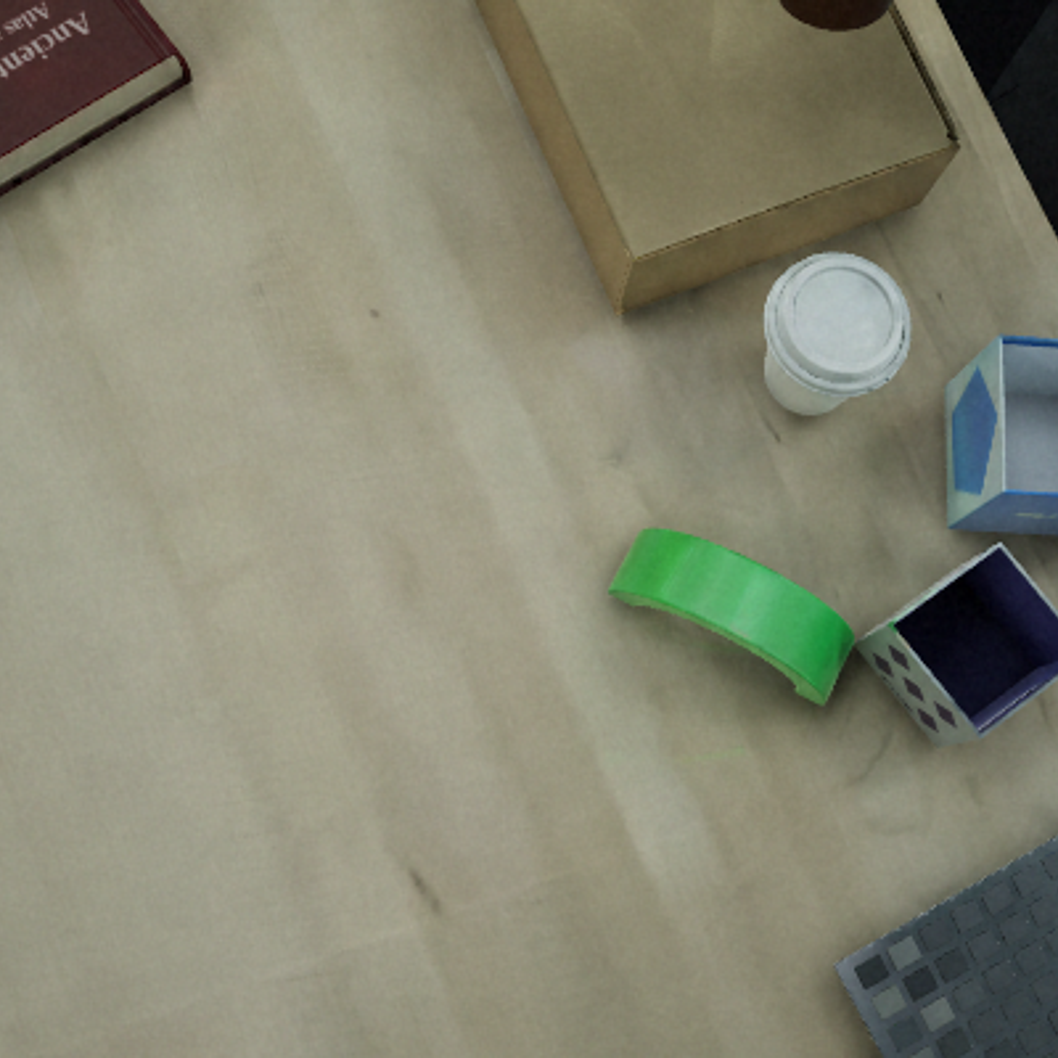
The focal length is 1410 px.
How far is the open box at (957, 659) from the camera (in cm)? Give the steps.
Real size ≈ 10.5 cm
Edges: (901, 703), (1044, 593)
Size in pixels = sqrt((1044 - 901)^2 + (703 - 593)^2) = 180 px
Depth = focal length * real size / size in pixels = 1410 * 10.5 / 180 = 82.2 cm
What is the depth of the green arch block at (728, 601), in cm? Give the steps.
Real size ≈ 13.6 cm
Edges: (629, 549), (843, 662)
Size in pixels = sqrt((843 - 629)^2 + (662 - 549)^2) = 242 px
Depth = focal length * real size / size in pixels = 1410 * 13.6 / 242 = 79.2 cm
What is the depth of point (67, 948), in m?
0.735
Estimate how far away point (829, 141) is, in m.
0.805
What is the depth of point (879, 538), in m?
0.847
